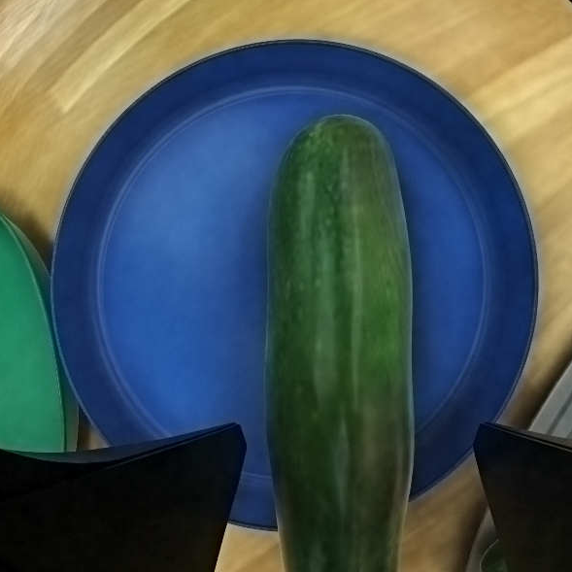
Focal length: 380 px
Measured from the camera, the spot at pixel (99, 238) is 15.6cm away.
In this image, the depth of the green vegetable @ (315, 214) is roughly 10.1cm.
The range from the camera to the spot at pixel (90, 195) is 14.7cm.
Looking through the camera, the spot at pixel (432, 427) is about 13.2cm away.
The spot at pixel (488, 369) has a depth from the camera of 12.5cm.
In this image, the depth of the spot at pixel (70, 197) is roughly 13.9cm.
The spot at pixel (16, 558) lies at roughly 2.9cm from the camera.
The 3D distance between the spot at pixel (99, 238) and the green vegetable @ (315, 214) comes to 10.5cm.
